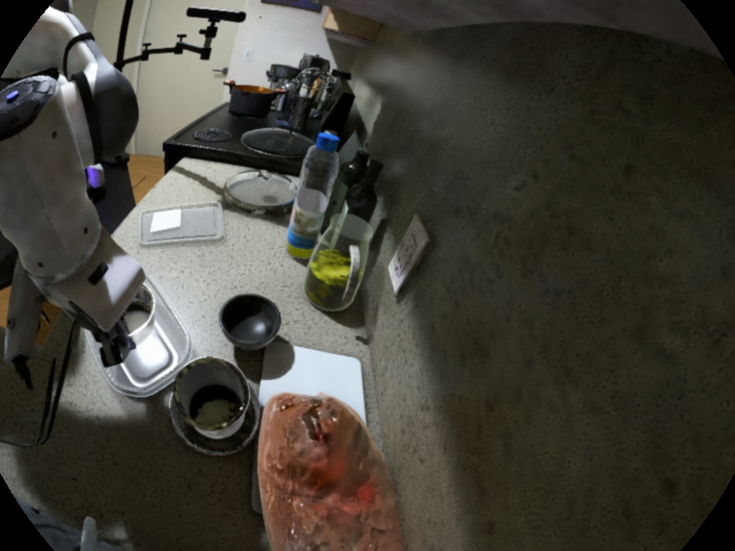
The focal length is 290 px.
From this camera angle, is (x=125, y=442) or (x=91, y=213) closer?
(x=91, y=213)

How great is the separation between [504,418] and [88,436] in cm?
52.7

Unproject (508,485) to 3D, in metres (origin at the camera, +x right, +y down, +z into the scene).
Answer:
(0.119, 0.177, 0.177)

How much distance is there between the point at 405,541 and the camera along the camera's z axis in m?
0.272

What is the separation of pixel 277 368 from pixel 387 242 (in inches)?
11.94

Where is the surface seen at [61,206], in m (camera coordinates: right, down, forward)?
(-0.205, -0.046, 0.109)

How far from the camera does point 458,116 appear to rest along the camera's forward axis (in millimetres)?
358

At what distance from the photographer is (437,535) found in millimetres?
226

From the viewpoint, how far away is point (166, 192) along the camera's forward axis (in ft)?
2.138

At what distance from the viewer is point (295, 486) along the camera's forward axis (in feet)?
0.870

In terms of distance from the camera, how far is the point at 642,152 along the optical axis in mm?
118

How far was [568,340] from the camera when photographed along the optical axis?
0.169 metres

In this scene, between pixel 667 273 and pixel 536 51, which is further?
pixel 536 51

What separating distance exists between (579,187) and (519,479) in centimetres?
23.9

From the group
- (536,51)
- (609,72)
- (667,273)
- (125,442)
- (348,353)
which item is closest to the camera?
(667,273)

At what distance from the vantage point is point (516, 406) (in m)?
0.200

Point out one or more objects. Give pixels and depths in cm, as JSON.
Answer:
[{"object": "clear plastic lid", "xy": [199, 223], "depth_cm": 60.6}, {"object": "glass jug", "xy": [343, 276], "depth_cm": 51.2}, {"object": "glass pot lid", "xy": [268, 199], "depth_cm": 73.1}, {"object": "small bowl", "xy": [251, 319], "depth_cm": 45.6}]

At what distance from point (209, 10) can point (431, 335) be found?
850mm
